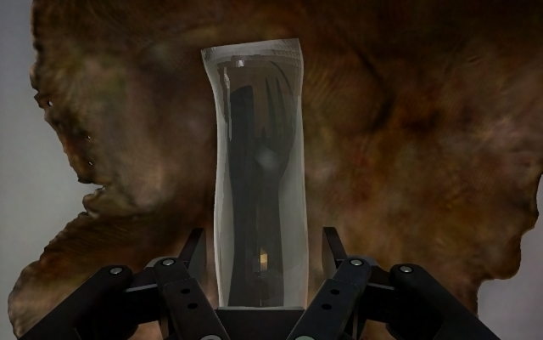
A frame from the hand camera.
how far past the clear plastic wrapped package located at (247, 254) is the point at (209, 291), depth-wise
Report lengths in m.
0.04 metres.
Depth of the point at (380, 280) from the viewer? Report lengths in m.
0.15 metres.
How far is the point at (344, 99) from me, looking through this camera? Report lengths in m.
0.19 metres.
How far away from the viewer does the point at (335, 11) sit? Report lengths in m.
0.17 metres.
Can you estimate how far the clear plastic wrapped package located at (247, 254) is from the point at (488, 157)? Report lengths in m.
0.12 metres.
